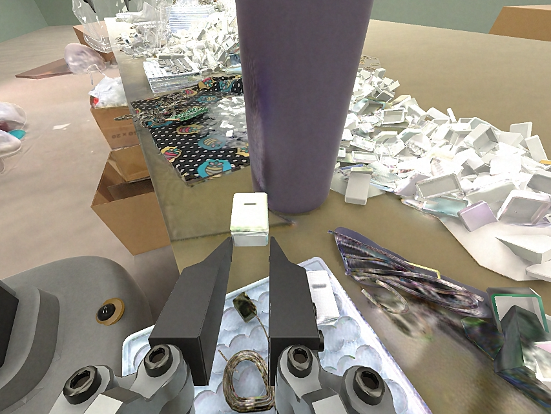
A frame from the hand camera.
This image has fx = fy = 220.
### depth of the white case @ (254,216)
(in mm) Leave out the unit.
109

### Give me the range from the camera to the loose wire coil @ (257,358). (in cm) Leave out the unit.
11

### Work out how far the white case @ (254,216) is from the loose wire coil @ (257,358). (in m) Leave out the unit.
0.07

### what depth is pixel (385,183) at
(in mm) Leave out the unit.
216

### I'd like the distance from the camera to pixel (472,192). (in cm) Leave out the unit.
18

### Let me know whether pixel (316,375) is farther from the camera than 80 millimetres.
no

